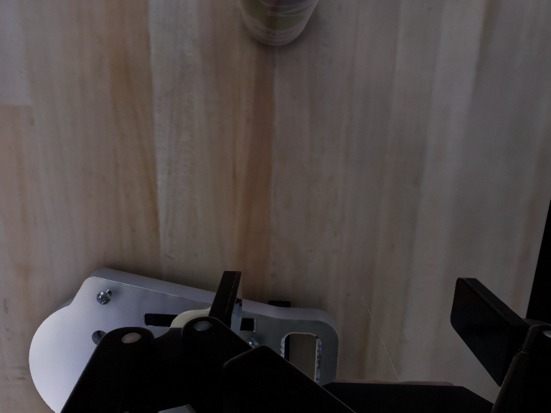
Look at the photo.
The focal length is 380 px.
Query: left/right distance from the fingertips to the point at x=34, y=373
Report lengths in m. Leave out the unit. Positive means right.
Result: -0.254
Query: how far is the point at x=163, y=328 off the gripper centerline, left or right? Report lengths in m. Leave out the unit. Positive means right.
Result: -0.129
Query: Side of the point at x=341, y=157 with respect to the end effector: left or right?
Result: right
Query: how much further forward from the gripper tips to the point at x=163, y=328
Report lengths in m. Leave out the unit.
Result: 0.141
Query: Along the gripper's pointing direction, how far is the fingertip plane from the point at x=341, y=157? Report lengths in m. Leave out the unit.
Result: 0.185
